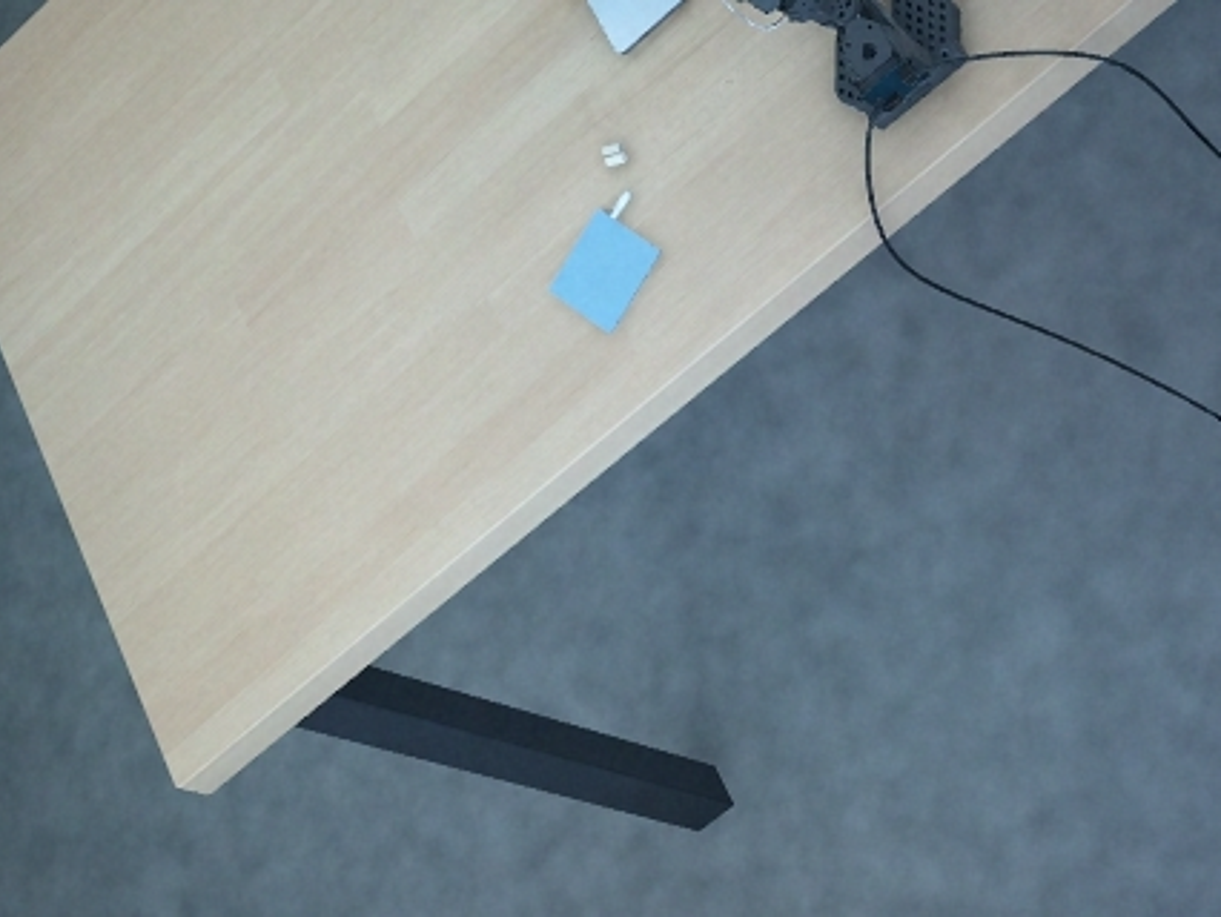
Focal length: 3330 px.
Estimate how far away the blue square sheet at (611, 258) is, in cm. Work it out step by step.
Physical span ~ 7.6 cm
Opposite edges: (579, 312), (629, 229)
Span in pixels = sqrt((629 - 579)**2 + (312 - 229)**2) = 97 px
Distance from the camera = focal length * physical span / span in pixels = 3330 * 7.6 / 97 = 260.9 cm
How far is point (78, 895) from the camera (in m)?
3.823
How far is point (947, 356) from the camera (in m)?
3.291
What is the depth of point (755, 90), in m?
2.565
